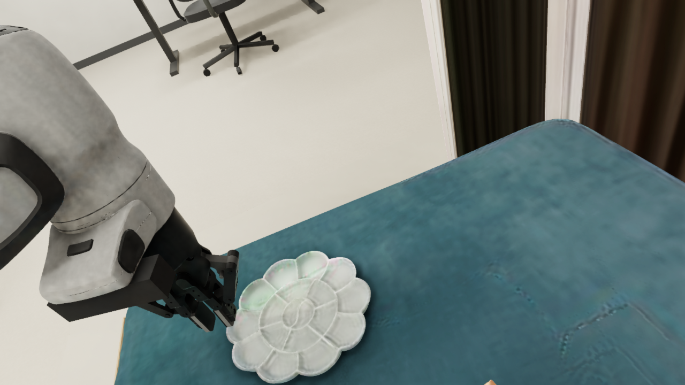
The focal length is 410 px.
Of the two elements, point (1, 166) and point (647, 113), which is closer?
point (1, 166)

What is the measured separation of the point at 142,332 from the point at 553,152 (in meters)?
0.607

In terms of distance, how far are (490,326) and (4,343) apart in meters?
1.990

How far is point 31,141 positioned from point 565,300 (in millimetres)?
470

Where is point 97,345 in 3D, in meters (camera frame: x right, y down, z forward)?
(-0.888, 0.553, 1.470)

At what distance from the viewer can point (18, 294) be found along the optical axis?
1841 millimetres

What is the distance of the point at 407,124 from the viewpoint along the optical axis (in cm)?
192.4

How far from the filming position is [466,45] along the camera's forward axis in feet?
3.352

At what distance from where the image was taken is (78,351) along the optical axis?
1.473 meters

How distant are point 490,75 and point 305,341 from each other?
77.6 cm

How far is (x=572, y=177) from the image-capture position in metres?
0.518

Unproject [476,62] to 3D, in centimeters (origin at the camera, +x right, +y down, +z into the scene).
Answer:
(33.2, -32.2, 100.9)

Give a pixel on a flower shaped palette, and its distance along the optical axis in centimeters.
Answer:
[305, 293], 50.4 centimeters

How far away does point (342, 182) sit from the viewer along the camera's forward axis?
1.748 metres

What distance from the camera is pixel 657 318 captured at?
36.8cm

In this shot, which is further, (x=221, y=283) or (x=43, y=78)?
(x=221, y=283)

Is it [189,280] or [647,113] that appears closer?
[189,280]

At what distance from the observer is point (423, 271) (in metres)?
0.480
